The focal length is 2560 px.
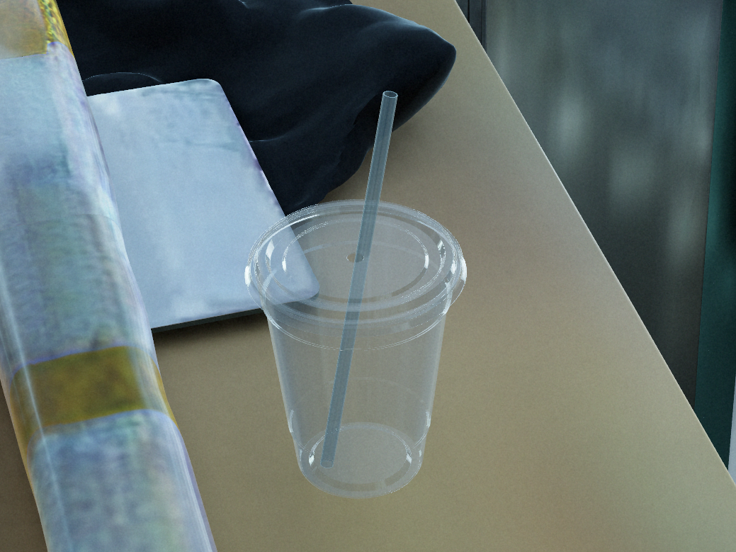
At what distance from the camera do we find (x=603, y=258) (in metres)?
1.289

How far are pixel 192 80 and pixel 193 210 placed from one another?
12.0 centimetres

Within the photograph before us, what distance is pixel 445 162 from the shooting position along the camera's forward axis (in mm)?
1366

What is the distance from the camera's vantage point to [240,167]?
1.333 meters

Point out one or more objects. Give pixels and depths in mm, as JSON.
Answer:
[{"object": "long wrapped roll", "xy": [1, 68], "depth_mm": 1301}, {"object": "drinking straw", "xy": [370, 196], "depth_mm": 1081}]

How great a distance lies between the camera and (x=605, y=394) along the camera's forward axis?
1.197 metres

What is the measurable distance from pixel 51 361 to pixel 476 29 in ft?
2.120

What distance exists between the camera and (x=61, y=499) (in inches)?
40.55

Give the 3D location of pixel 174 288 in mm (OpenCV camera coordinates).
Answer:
(-95, 6, 1251)

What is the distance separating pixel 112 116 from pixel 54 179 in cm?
16.5

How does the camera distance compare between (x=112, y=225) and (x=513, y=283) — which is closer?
(x=112, y=225)

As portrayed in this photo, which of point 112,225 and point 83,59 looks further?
point 83,59

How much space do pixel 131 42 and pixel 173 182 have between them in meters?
0.153

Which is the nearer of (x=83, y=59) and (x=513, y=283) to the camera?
(x=513, y=283)

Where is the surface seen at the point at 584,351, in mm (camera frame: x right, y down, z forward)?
(104, 36, 1224)

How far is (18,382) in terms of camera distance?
109.8 cm

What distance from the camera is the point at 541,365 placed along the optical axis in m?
1.216

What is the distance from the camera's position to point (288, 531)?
3.674 feet
